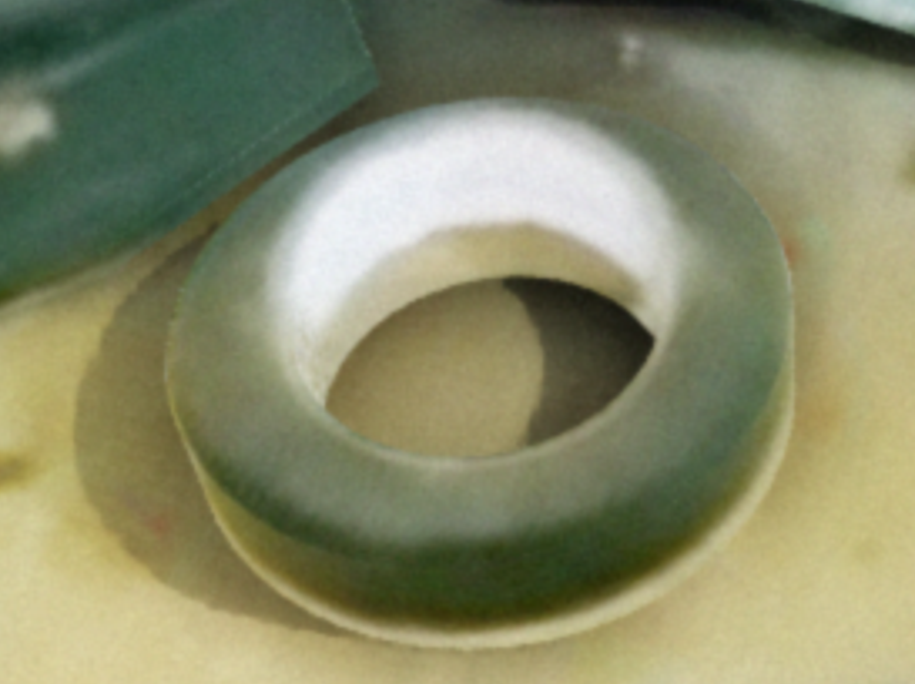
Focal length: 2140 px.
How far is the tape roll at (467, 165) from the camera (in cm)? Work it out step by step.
Actual span: about 6.6 cm
Edges: (194, 471), (790, 272)
Apparent span = sqrt((790 - 194)^2 + (471 - 272)^2) = 628 px
Distance = focal length * actual span / apparent span = 2140 * 6.6 / 628 = 22.5 cm
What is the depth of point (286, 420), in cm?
22.3
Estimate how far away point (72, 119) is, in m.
0.272
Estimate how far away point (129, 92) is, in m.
0.274
